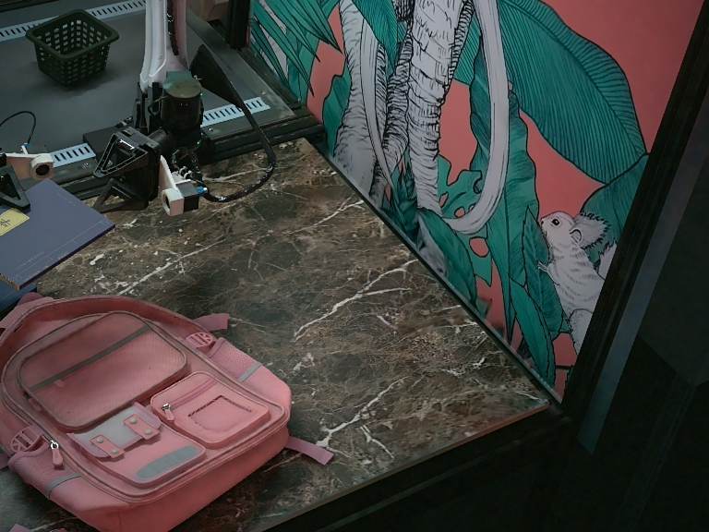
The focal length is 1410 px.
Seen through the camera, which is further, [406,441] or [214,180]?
[214,180]

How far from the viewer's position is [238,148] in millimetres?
2472

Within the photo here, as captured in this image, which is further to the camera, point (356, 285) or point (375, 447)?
point (356, 285)

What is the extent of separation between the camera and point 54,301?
2067 millimetres

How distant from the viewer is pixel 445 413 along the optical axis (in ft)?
6.785

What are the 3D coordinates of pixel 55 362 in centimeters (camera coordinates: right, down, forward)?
(-41.6, 13.4, 197.0)

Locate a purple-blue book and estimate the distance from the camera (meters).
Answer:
(48, 213), 1.970 meters

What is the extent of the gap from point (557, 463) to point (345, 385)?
14.52 inches

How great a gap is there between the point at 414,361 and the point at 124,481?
519 millimetres

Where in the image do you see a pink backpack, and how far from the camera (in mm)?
(184, 418), 1932 mm

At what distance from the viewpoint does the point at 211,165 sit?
7.940 feet

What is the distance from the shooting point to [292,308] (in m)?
2.186

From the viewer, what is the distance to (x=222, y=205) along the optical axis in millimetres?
2346

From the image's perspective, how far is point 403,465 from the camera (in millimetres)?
1986

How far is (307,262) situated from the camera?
227.1cm

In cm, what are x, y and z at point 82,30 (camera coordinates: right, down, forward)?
(-49.8, -43.0, 259.0)

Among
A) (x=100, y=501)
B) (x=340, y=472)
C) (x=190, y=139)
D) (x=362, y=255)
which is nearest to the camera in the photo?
(x=100, y=501)

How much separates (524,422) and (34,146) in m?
0.829

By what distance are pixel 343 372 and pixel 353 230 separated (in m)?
0.328
